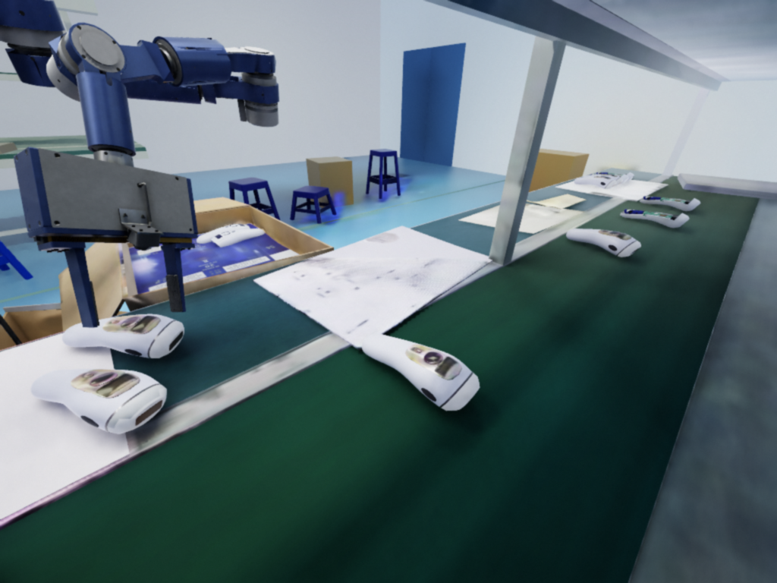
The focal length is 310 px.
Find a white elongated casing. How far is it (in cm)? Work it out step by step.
Pixel: (228, 236)
Edge pixels: (213, 242), (262, 229)
Apparent span = √((262 − 213)² + (242 − 229)²) = 51 px
Real span ≈ 16.8 cm
Depth = focal length × real span ÷ apparent span = 310 × 16.8 ÷ 51 = 102.1 cm
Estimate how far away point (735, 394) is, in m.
0.436
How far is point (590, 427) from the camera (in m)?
0.391
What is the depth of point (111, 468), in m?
0.333
